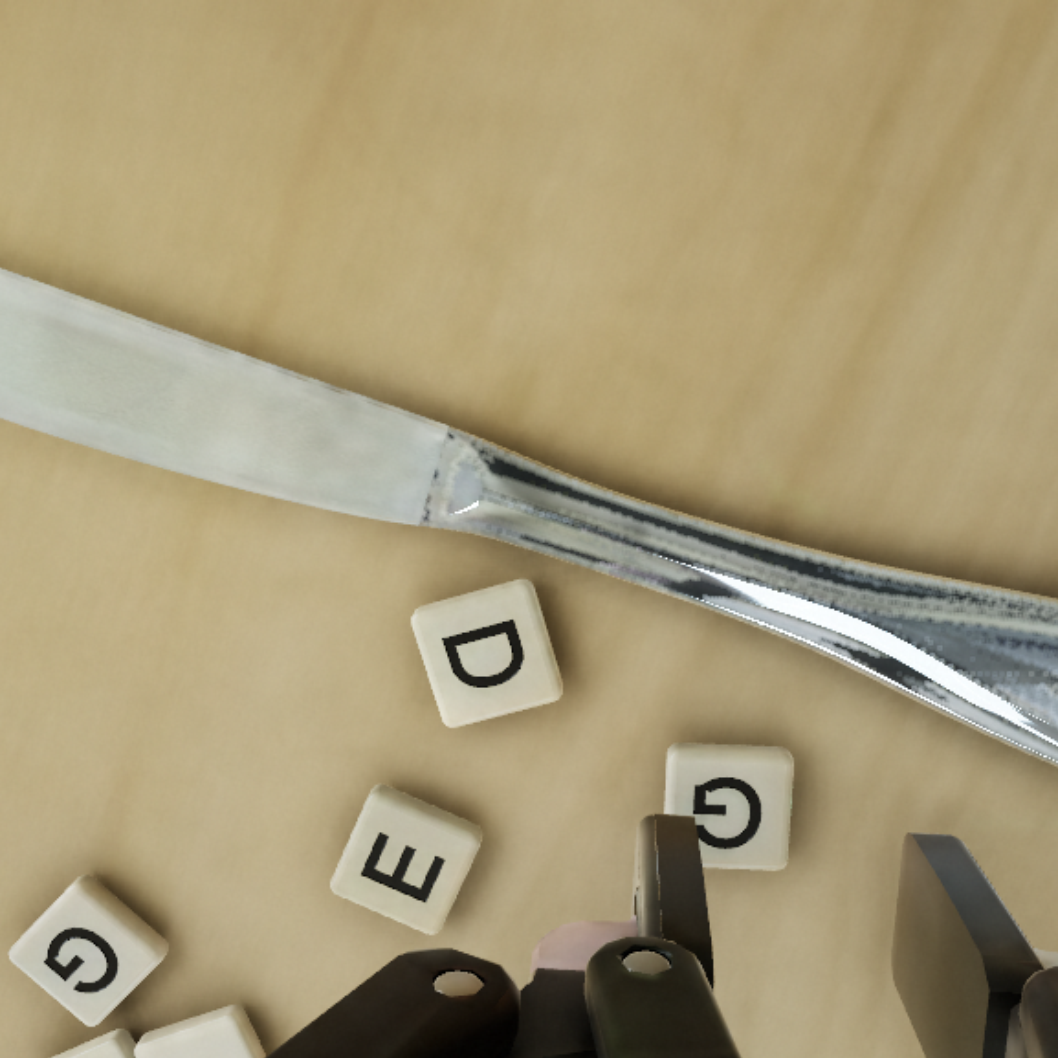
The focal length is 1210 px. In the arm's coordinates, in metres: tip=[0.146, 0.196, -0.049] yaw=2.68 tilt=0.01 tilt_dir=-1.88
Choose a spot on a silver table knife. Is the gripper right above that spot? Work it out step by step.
Silver table knife: at (125, 389)
Where the gripper would land: (773, 829)
Error right in the image: about -0.099 m
Error up in the image: about 0.062 m
Image right, in the arm's axes = (cos(yaw), sin(yaw)) = (cos(2.68), sin(2.68)) = (-0.895, 0.445)
Image up, in the arm's axes = (-sin(yaw), cos(yaw)) = (-0.445, -0.895)
Move = error right * image right + error up * image up = -0.099 * (-0.895, 0.445) + 0.062 * (-0.445, -0.895) = (0.061, -0.100) m
Goal = tip + move = (0.146, 0.196) + (0.061, -0.100) = (0.207, 0.096) m
Distance to move = sqrt(0.061^2 + (-0.100)^2) = 0.117 m
Lined up (within 0.02 m)? 0.117 >= 0.02, so no
